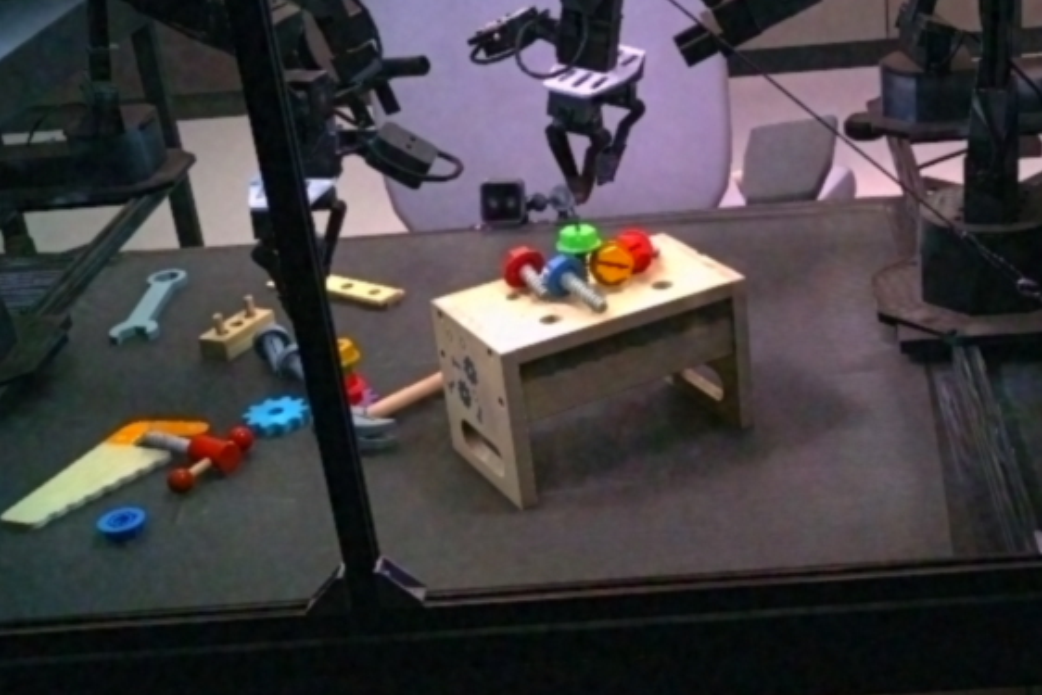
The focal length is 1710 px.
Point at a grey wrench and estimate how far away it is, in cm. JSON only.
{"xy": [139, 319], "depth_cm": 162.1}
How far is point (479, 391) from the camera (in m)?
1.257
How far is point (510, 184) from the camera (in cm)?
177.2
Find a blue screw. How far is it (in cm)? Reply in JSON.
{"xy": [566, 275], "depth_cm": 126.5}
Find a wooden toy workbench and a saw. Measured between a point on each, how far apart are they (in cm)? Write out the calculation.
Wooden toy workbench: at (651, 319), depth ~ 125.3 cm
Saw: at (62, 490), depth ~ 132.7 cm
Gap in the image plane ~ 47.9 cm
Depth gap = 132.7 - 125.3 = 7.4 cm
Distance = sqrt(gap in the image plane**2 + depth gap**2) = sqrt(47.9**2 + 7.4**2) = 48.5 cm
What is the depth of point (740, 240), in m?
1.706
